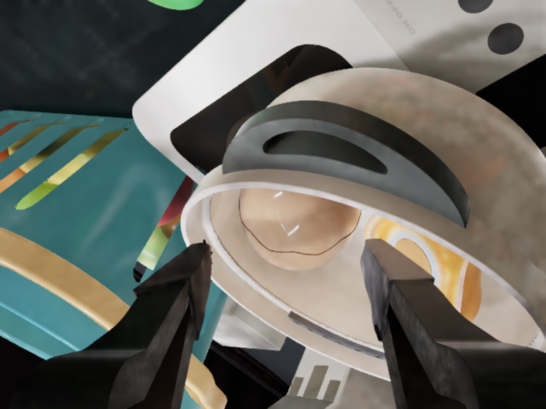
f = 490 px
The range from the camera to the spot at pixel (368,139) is 94mm.
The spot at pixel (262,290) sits 198mm from the camera.
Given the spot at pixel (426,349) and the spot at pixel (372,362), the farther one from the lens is the spot at pixel (372,362).
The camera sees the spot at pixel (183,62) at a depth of 183mm.
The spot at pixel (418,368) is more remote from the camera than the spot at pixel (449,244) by 32mm.
